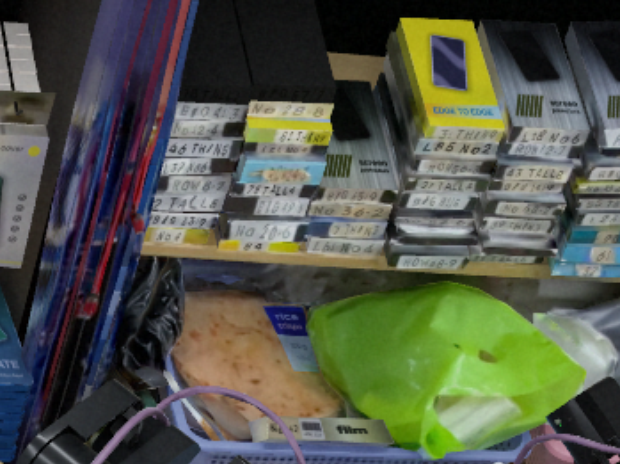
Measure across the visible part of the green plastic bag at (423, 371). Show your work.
Real span: about 24.5 cm
Endpoints: (334, 391), (555, 343)
Apparent span = sqrt((555 - 334)^2 + (391 - 343)^2) = 226 px
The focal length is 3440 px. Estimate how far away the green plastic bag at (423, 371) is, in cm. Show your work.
Distance = focal length * real span / apparent span = 3440 * 24.5 / 226 = 372.9 cm
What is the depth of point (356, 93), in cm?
368.9
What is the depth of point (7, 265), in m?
3.648
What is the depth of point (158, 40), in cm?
336.2
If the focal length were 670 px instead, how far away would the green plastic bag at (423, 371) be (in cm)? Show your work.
Distance = focal length * real span / apparent span = 670 * 24.5 / 226 = 72.6 cm
